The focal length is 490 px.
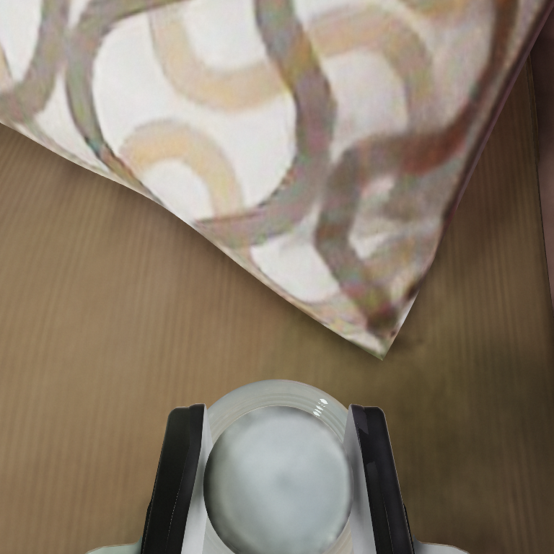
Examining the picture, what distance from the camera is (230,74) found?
277 millimetres

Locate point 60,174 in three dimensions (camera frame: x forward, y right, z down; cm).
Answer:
(35.0, -15.5, -7.3)

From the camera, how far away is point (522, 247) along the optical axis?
0.356m

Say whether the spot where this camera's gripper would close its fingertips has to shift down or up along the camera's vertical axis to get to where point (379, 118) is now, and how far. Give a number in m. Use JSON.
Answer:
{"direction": "up", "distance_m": 0.121}

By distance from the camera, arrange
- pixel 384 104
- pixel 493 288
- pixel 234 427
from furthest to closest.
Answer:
pixel 493 288 > pixel 384 104 > pixel 234 427

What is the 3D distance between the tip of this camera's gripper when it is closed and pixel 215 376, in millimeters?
205

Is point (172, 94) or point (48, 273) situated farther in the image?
point (48, 273)

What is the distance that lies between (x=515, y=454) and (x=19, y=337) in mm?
315

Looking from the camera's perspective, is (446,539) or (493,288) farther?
(493,288)

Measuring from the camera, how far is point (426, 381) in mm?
317

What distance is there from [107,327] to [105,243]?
0.058 meters

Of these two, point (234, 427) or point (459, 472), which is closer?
point (234, 427)

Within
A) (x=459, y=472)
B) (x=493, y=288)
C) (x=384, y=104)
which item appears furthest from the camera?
(x=493, y=288)

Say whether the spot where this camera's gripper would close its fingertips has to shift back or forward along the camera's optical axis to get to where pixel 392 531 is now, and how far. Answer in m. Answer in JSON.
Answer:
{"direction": "back", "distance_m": 0.028}

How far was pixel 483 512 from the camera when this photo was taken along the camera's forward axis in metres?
0.292

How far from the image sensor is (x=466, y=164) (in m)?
0.278

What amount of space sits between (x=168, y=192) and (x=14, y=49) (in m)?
0.134

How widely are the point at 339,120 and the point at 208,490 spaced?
0.222 m

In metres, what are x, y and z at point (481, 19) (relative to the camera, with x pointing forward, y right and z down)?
(0.264, 0.111, -0.140)

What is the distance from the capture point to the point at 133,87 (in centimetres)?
28.9

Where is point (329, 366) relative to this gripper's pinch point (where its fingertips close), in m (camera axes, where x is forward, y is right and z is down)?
(0.208, 0.034, 0.025)

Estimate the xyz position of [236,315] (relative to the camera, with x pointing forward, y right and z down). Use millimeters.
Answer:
(319, -27, 25)

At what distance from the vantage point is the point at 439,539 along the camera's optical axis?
28.6cm

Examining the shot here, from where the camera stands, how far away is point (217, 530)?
91mm

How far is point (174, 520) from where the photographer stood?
8.1 cm

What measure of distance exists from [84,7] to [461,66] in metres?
0.222

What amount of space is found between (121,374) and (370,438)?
0.238 m
